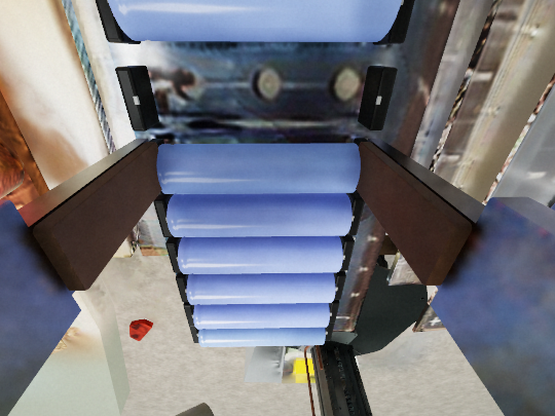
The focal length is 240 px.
### From this vantage point, how far off is the small red scrap at 135,327?
1.363 m

### For the spot at pixel 211,200 and the spot at pixel 29,242, which is farther from the camera?
the spot at pixel 211,200

### In the actual world, the spot at pixel 349,59 is how far from the small red scrap at 135,327?
1.698 m

### Distance between the spot at pixel 501,59 and the spot at pixel 29,242 please
0.163 m

### how far is the spot at pixel 211,200 from the spot at pixel 407,52 in real life
0.081 m

